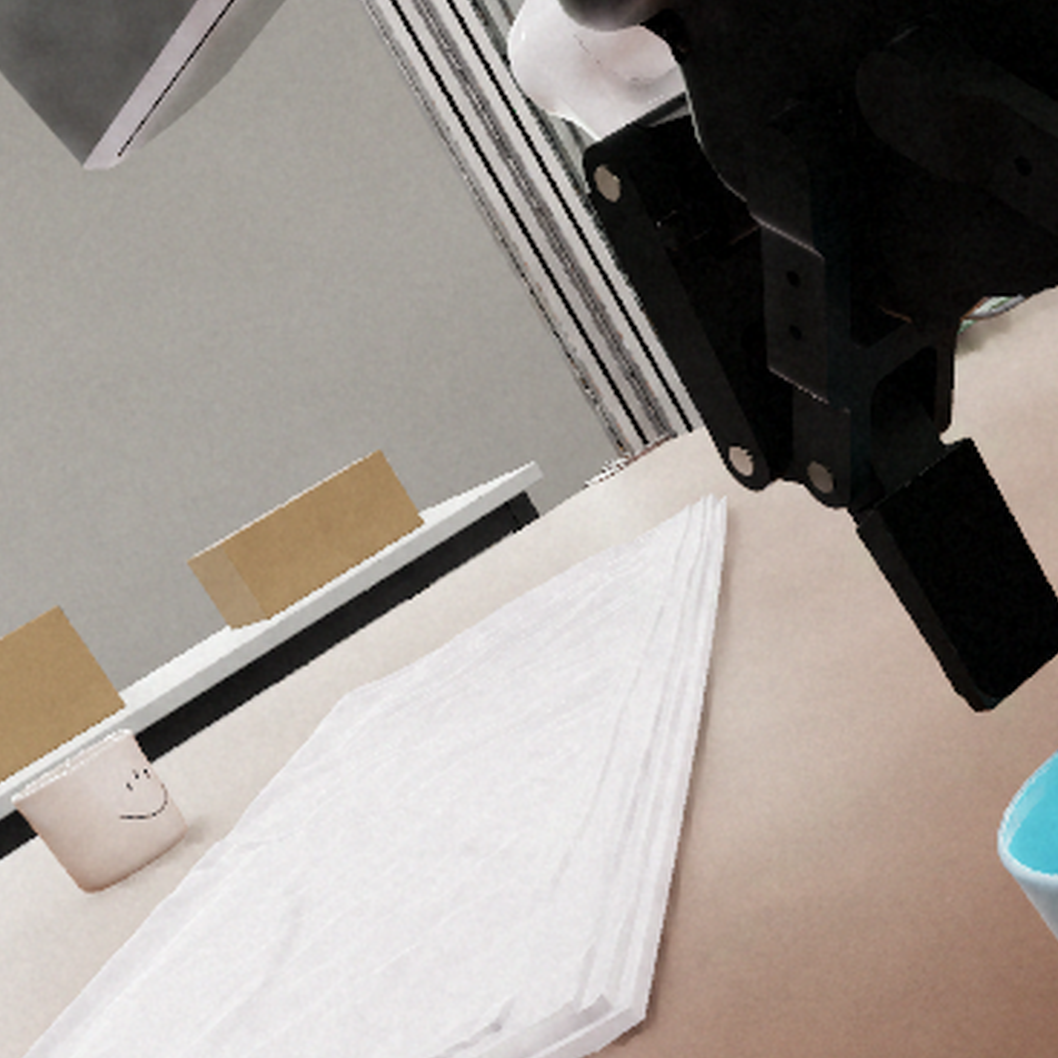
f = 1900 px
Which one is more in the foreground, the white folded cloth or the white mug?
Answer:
white folded cloth
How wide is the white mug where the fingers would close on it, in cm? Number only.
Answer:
8.7
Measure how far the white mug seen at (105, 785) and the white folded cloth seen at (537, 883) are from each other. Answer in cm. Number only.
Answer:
71.9
